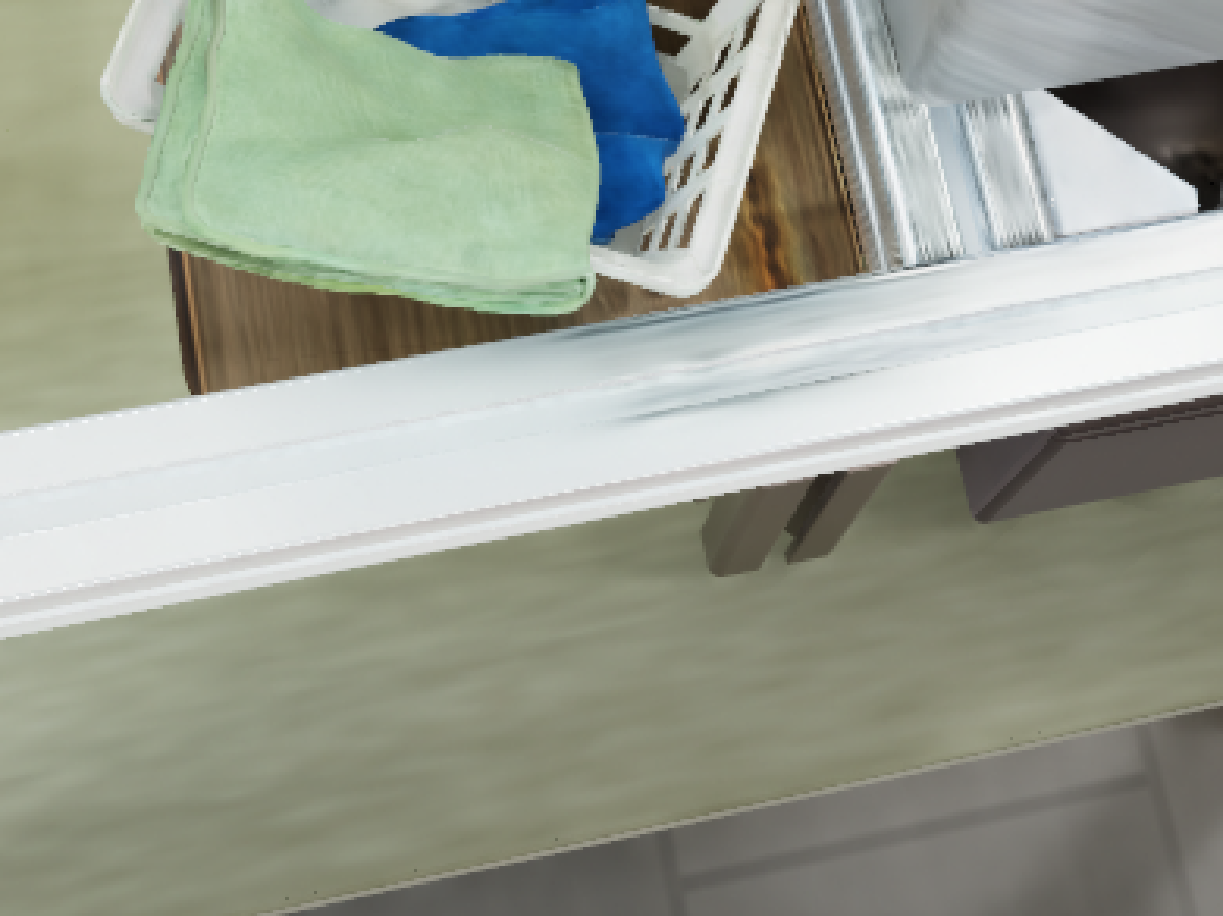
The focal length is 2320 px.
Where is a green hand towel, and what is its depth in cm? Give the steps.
Pixel: (437, 170)
Endpoints: (166, 79), (598, 197)
Span in pixels = sqrt((598 - 166)**2 + (197 - 79)**2) = 448 px
Real span ~ 10.1 cm
Depth = focal length * real span / span in pixels = 2320 * 10.1 / 448 = 52.3 cm
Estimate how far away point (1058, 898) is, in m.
1.411
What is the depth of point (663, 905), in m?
1.376
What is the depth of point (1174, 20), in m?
0.560
